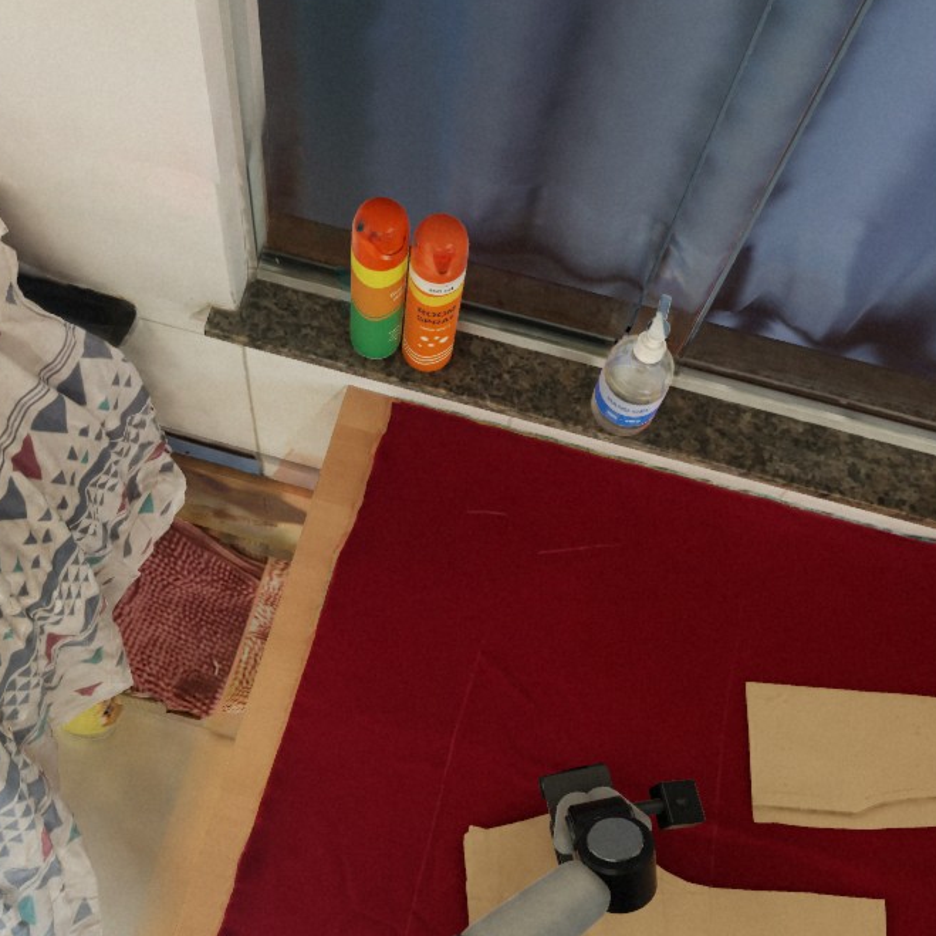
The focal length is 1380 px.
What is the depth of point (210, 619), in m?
2.02
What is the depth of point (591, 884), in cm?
111.3
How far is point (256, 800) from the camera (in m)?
1.44
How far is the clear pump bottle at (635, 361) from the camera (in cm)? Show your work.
Physical size: about 6.7 cm
Endpoints: (610, 349), (671, 379)
Apparent size = sqrt((671 - 610)^2 + (379 - 349)^2) = 68 px
Distance = focal length * physical size / apparent size = 1380 * 6.7 / 68 = 136.0 cm
